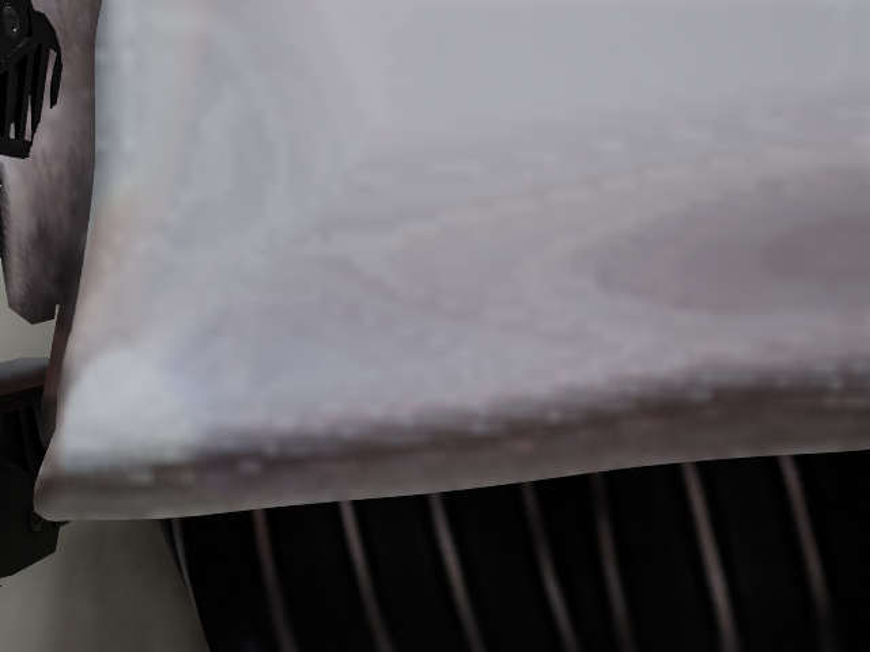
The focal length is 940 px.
**Question:** What's the left-right separation from the fingertips to the surface at (44, 332)? (Unit: meters) A rough figure will do. Number only. Use signs: + is right.
**Answer:** -0.02

**Question:** Looking at the wrist feed, should the fingers be moved up or down to point at the surface at (44, 332)?
**Answer:** down

**Question:** What is the remaining forward travel for the fingers to reach the surface at (44, 332)? (Unit: meters) A rough figure will do. Number only.
**Answer:** 0.03

